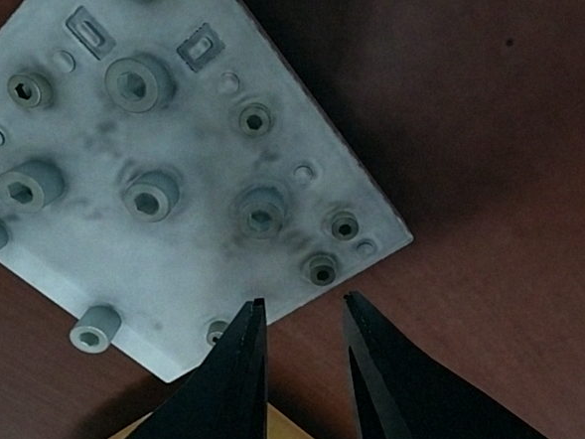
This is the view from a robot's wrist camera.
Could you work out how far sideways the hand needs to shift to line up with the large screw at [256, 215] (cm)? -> Should be 1.3 cm left.
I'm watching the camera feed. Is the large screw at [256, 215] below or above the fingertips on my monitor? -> In the picture, the large screw at [256, 215] is above the fingertips.
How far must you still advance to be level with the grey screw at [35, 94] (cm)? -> Roughly 1.4 cm ahead of the tips.
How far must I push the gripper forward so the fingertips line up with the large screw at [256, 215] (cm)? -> Estimated 1.2 cm.
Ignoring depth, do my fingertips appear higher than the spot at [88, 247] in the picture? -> No.
